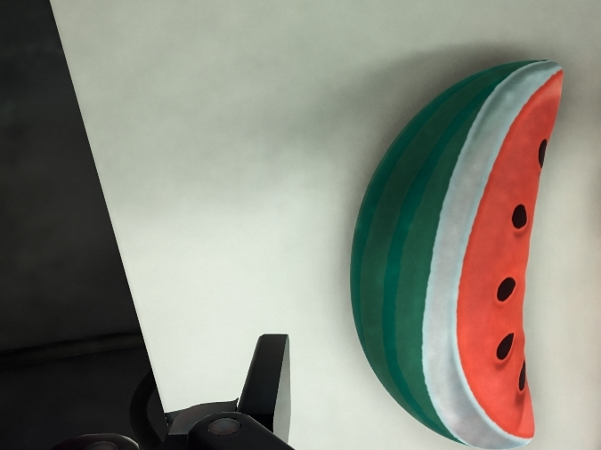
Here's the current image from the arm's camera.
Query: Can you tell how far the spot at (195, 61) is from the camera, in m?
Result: about 0.224 m
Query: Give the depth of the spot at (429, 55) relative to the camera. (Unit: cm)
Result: about 21.9 cm
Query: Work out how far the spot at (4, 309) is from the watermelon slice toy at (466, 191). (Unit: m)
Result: about 1.048 m
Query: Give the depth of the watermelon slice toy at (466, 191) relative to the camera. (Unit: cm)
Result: about 18.5 cm
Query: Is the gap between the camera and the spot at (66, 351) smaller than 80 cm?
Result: nope
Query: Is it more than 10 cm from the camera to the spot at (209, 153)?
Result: yep
